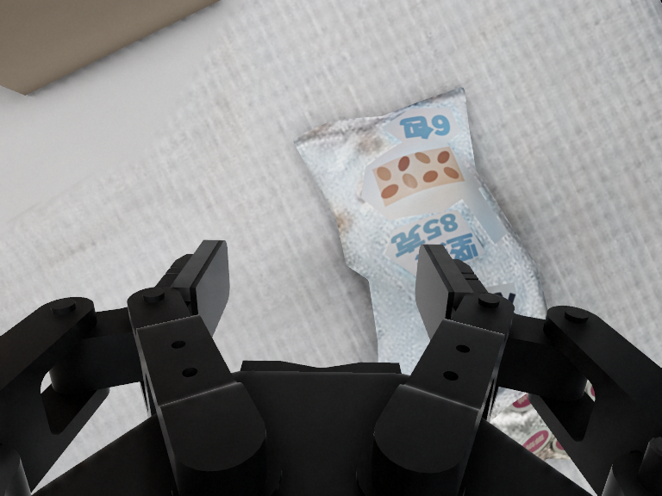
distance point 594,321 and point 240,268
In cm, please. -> 22.9cm
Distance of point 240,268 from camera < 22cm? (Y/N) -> N
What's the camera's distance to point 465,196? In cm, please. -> 26.9cm
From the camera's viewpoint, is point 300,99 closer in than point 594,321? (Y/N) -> N
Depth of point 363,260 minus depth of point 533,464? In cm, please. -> 21.1cm
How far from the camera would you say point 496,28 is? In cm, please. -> 29.0cm
